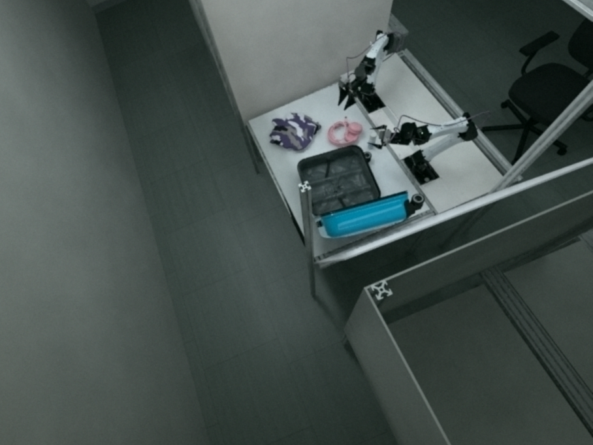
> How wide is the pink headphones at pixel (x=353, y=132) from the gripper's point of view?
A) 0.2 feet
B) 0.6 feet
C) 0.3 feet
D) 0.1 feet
B)
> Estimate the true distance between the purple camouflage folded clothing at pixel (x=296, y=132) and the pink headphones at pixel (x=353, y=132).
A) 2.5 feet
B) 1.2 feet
B)
